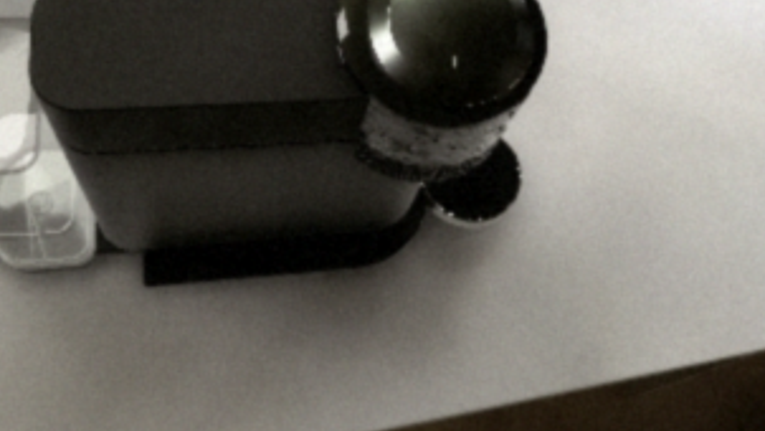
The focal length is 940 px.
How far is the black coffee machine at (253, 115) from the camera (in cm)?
52.7
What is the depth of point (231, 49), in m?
0.530
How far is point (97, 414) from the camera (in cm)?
69.8
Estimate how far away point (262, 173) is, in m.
0.623
